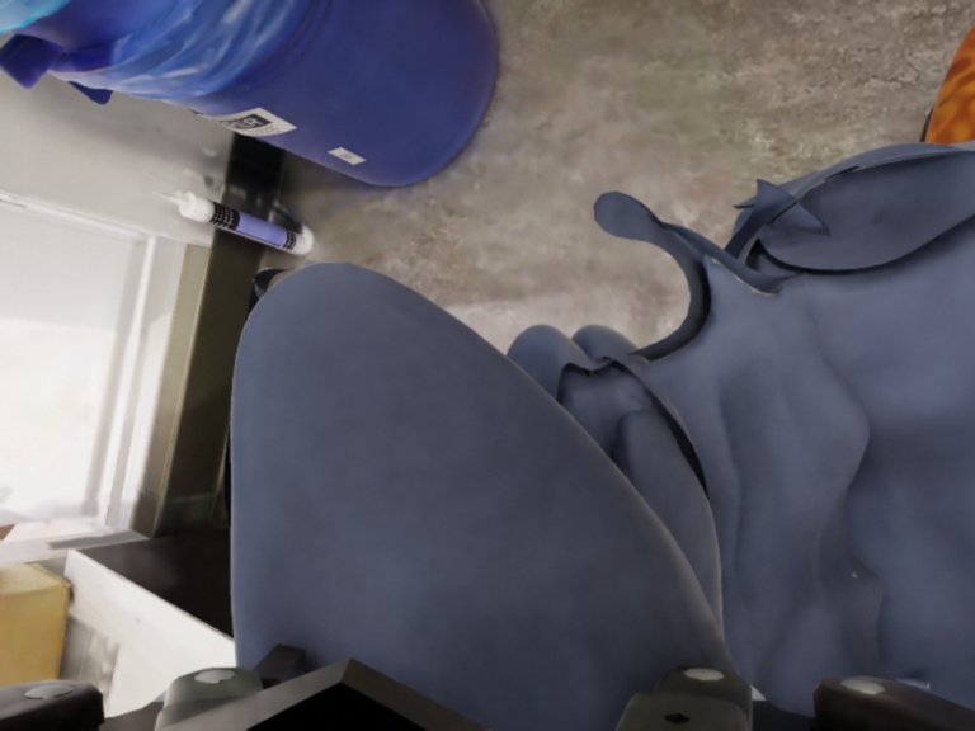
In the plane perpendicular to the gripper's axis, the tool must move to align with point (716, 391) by 6.8 centimetres to the right and 6.1 centimetres up.
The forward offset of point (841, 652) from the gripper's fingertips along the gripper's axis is 7.6 centimetres.
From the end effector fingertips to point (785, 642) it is 10.6 centimetres.
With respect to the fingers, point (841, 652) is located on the right.
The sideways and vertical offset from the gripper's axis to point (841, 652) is 10.9 centimetres to the right and 1.6 centimetres down.
